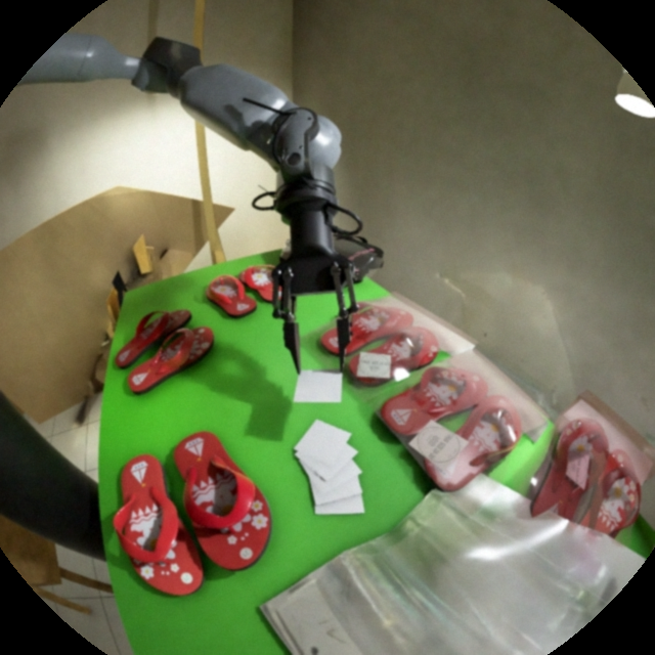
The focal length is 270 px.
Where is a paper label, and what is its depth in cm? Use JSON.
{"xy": [322, 383], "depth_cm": 28.7}
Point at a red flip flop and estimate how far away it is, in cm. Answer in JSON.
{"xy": [164, 363], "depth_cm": 35.1}
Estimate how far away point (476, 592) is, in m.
0.122
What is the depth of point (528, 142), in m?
0.442
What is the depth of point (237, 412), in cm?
32.2
